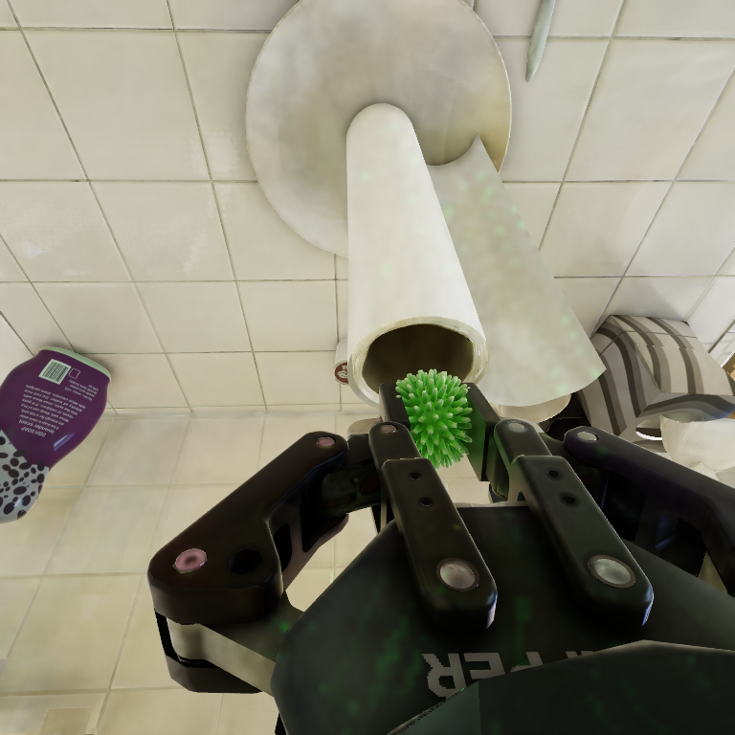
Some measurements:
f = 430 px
need distance the white paper roll located at (441,225) to the green spiky ball located at (435,436)
12.8 centimetres.
Estimate the distance from the camera to the white utensil located at (540,28).
32.6 centimetres.
Find the distance between the white utensil located at (540,28) and point (433,116).
9.5 centimetres.
Estimate the distance that separates point (420,493) and point (385,169).
22.6 centimetres.
